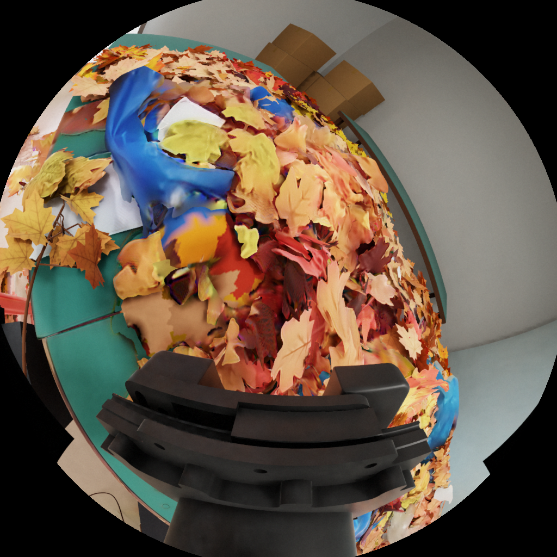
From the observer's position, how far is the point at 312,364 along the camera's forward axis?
23.0 cm

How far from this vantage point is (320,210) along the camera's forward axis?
27.7 centimetres

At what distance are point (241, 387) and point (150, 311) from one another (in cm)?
13.0

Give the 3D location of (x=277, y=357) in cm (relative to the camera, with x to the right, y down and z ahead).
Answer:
(-0.1, 7.4, 17.6)

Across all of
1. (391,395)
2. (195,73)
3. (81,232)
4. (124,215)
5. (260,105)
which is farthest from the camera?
(260,105)

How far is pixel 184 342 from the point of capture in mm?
196

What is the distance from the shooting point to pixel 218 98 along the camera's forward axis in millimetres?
225

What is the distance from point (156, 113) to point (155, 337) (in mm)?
299

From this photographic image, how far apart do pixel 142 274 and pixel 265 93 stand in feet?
1.578

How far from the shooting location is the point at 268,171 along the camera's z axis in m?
0.245

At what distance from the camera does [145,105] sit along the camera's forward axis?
0.673 feet

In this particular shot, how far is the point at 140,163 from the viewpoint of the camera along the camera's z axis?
153mm

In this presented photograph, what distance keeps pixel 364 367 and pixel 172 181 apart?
0.205 m

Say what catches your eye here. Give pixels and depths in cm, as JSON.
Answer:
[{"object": "blue plastic bag", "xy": [144, 160], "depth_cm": 15.1}, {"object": "tan leaf", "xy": [297, 332], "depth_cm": 20.1}]

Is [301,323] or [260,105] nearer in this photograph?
[301,323]

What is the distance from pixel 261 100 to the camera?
1.382 ft

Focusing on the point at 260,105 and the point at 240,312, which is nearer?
the point at 240,312

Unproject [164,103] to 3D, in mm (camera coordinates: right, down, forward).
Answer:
(-181, -278, 190)
